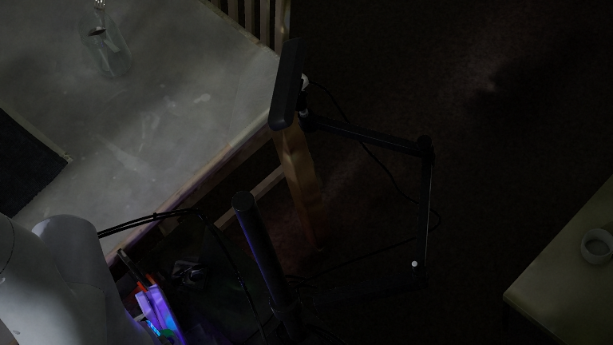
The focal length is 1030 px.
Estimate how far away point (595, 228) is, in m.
2.07
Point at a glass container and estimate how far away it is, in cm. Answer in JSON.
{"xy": [104, 49], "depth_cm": 201.4}
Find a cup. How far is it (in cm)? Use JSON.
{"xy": [591, 247], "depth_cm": 209.7}
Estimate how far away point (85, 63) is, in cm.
213.0
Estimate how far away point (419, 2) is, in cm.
301.8
